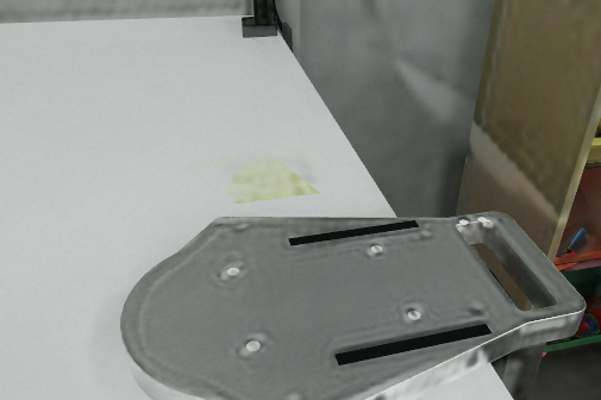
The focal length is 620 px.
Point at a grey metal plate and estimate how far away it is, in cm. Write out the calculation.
Pixel: (243, 317)
Opposite edges: (122, 343), (573, 335)
Size in pixels = √((573 - 122)² + (343 - 335)²) = 451 px
Physical size ≈ 27.3 cm
Depth = focal length × physical size / size in pixels = 620 × 27.3 / 451 = 37.5 cm
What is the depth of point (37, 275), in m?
0.419
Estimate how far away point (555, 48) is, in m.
0.819
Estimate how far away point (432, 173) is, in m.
1.293
